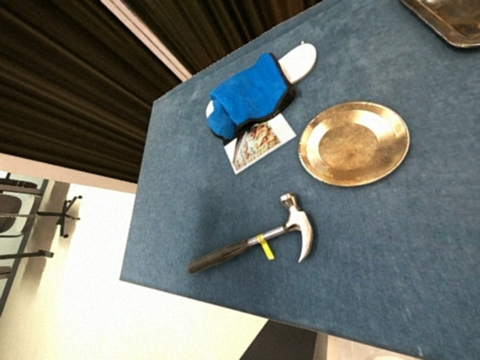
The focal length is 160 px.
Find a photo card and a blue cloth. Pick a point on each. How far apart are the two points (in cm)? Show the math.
Photo card: at (253, 143), depth ≈ 34.9 cm
Blue cloth: at (259, 100), depth ≈ 33.2 cm
Gap across the image ≈ 8.5 cm
Depth gap = 34.9 - 33.2 = 1.7 cm
Total distance = √(gap across the image² + depth gap²) = √(8.5² + 1.7²) = 8.7 cm
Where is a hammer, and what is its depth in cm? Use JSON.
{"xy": [205, 262], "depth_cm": 31.0}
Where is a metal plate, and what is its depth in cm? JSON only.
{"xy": [371, 132], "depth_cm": 24.9}
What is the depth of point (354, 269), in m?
0.220
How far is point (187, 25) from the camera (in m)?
0.508
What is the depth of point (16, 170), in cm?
62.1
